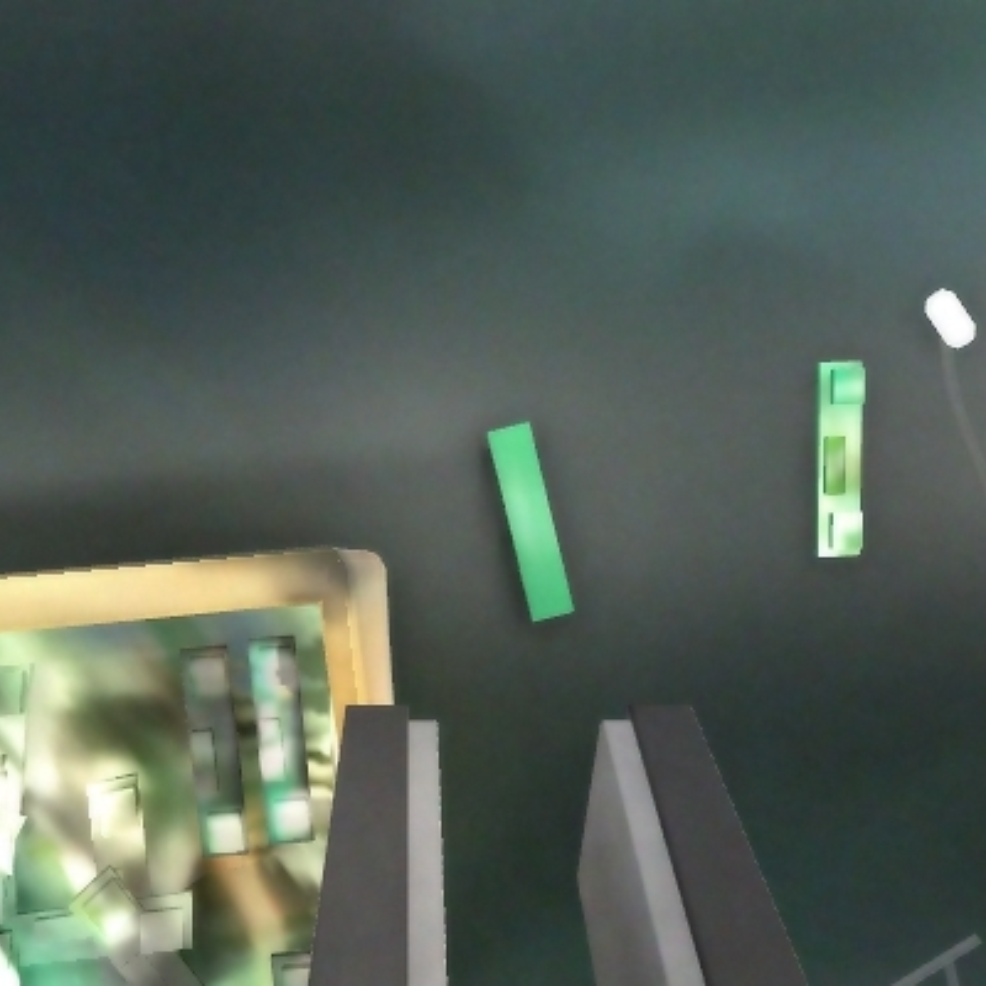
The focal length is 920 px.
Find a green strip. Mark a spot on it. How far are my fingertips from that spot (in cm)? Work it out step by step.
Where the fingertips would meet: pixel (511, 802), depth ≈ 10.3 cm
Green strip: pixel (844, 378), depth ≈ 18.4 cm
Forward = object depth - fingertip depth = 18.4 - 10.3 = 8.1 cm
Right of the fingertips ≈ 7.6 cm
Down from the fingertips ≈ -5.8 cm
Straight-line distance = √(forward² + right² + down²) = √(8.1² + 7.6² + (-5.8)²) = 12.5 cm
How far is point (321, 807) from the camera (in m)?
0.176
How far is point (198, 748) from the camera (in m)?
0.167
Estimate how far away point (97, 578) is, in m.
0.124
